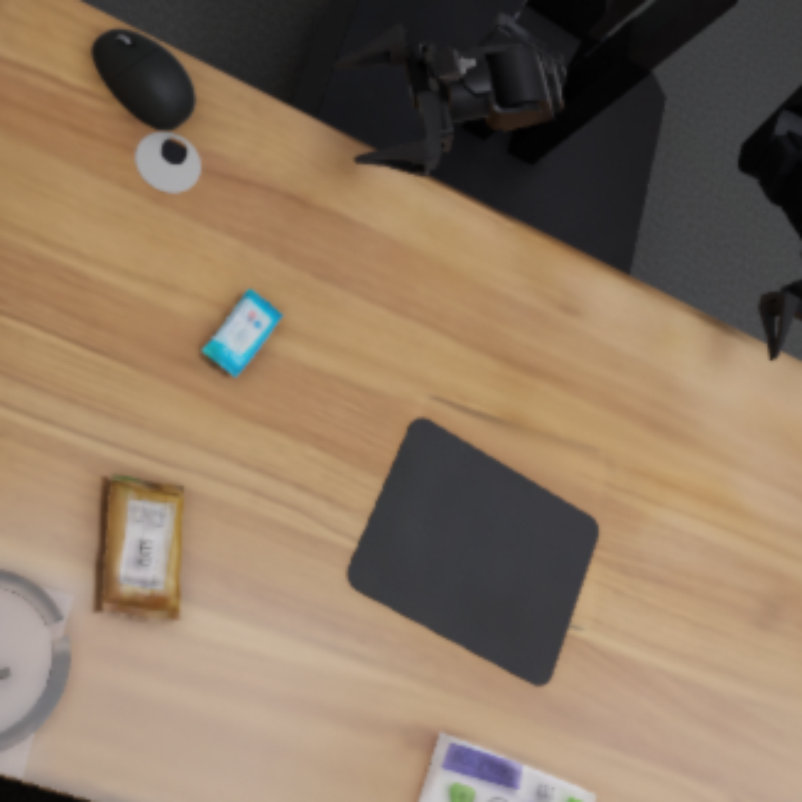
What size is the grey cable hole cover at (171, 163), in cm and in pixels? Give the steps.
Real span ≈ 6.8 cm
Edge pixels: (134, 163), (201, 163)
Span in pixels = 201 − 134 = 67 px
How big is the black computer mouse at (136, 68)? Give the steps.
Real span ≈ 12.0 cm
Edge pixels: (102, 34), (187, 120)
Span in pixels = √((187 − 102)² + (120 − 34)²) = 121 px
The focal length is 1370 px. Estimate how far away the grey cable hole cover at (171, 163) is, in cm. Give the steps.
Distance from the camera = focal length × real span / span in pixels = 1370 × 6.8 / 67 = 139.0 cm
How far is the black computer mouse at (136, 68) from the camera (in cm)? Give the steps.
Distance from the camera = focal length × real span / span in pixels = 1370 × 12.0 / 121 = 135.9 cm
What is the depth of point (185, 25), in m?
2.351
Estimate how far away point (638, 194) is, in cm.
243.7
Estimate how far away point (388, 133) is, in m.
2.194
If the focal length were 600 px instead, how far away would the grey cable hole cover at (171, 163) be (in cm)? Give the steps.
Distance from the camera = focal length × real span / span in pixels = 600 × 6.8 / 67 = 60.9 cm
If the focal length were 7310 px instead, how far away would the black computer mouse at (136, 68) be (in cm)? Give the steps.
Distance from the camera = focal length × real span / span in pixels = 7310 × 12.0 / 121 = 725.0 cm
